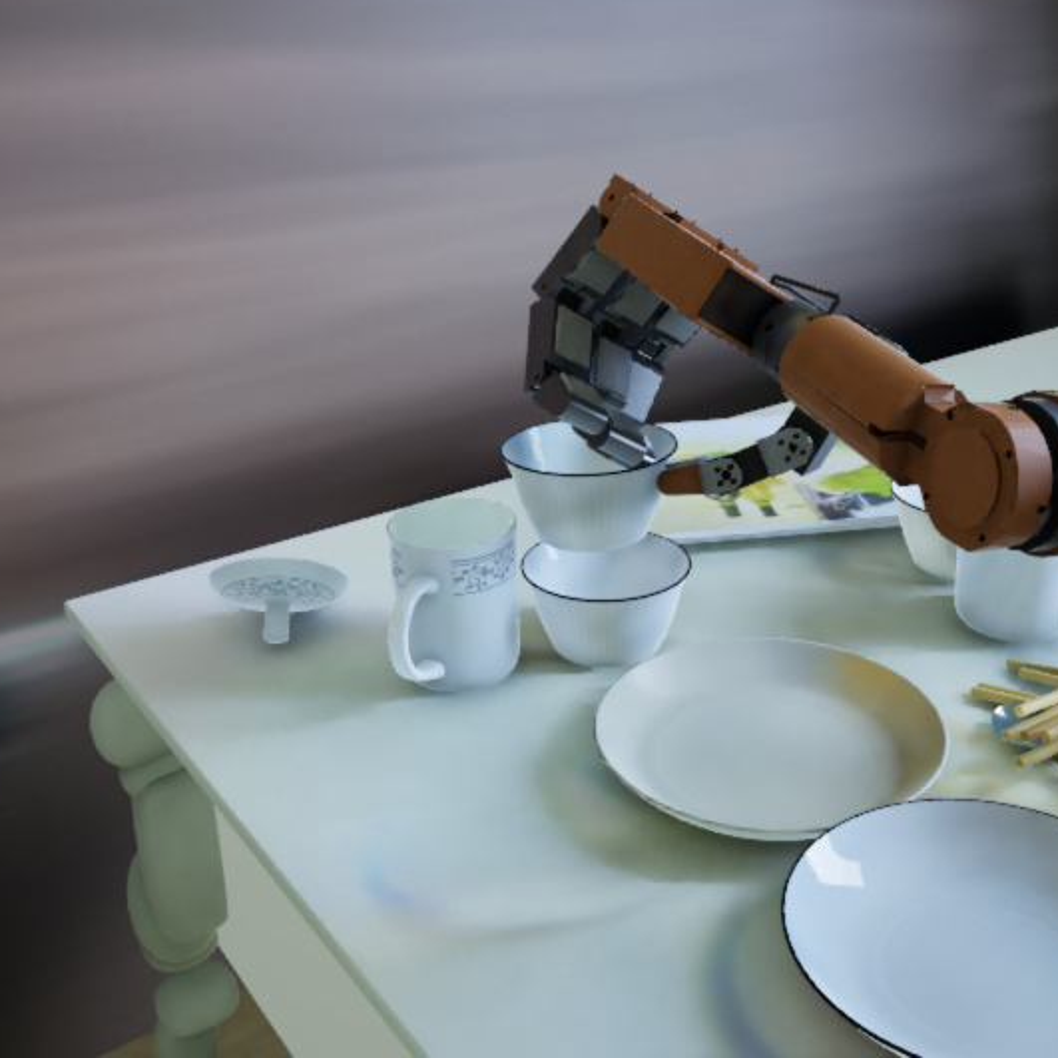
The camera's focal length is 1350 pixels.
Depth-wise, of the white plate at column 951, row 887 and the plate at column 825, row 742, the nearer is the white plate.
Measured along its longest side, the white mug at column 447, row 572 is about 4.9 inches.
